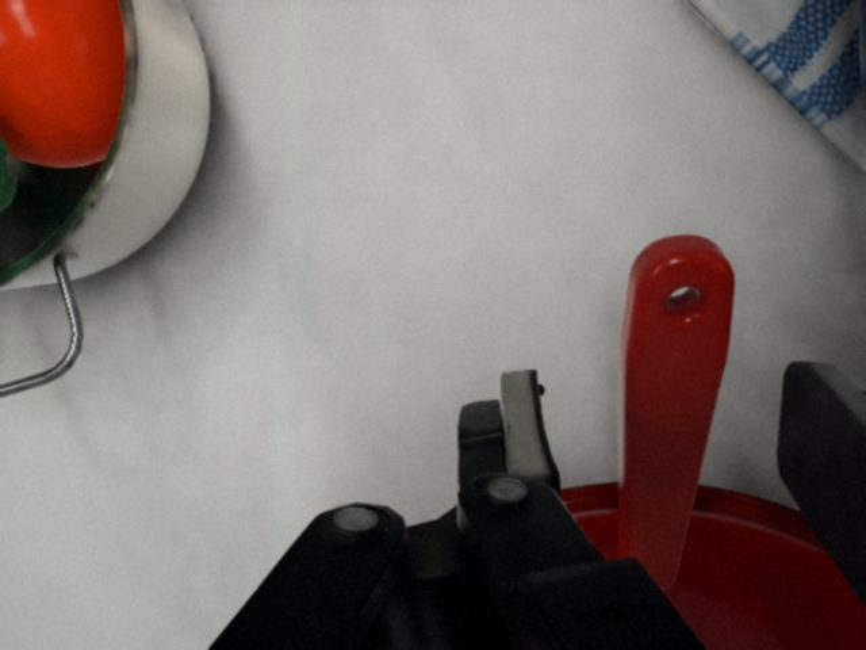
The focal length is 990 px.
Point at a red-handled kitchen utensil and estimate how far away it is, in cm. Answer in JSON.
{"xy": [665, 404], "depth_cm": 16.8}
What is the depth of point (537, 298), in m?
0.245
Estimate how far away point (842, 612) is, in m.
0.219
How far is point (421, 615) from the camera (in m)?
0.114
